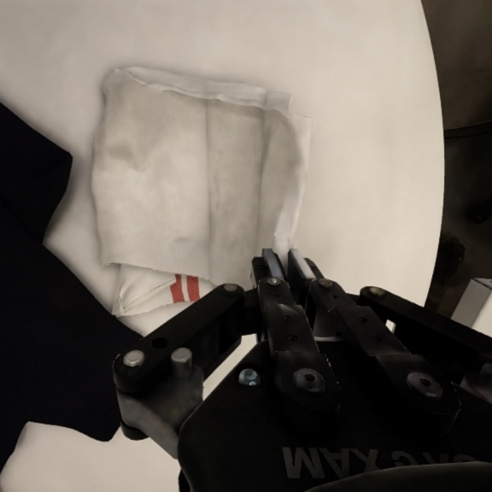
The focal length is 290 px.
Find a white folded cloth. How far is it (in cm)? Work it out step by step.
Position in the image: (203, 225)
Opposite edges: (180, 302), (211, 80)
Apparent span = sqrt((211 - 180)^2 + (302 - 80)^2) = 224 px
Actual span ≈ 17.6 cm
Depth = focal length * actual span / apparent span = 290 * 17.6 / 224 = 22.8 cm
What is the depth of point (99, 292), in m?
0.261
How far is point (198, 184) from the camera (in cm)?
22.3
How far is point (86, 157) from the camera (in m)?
0.217
